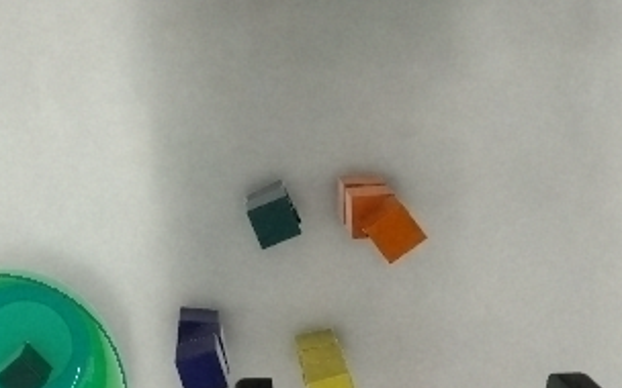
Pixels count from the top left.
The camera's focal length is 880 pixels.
the point at x=293, y=329 depth from viewpoint	59 centimetres.
the point at x=162, y=9 / the dark teal cube @ x=277, y=211 distance	14 centimetres.
the yellow cube @ x=338, y=386 z distance from camera	52 centimetres.
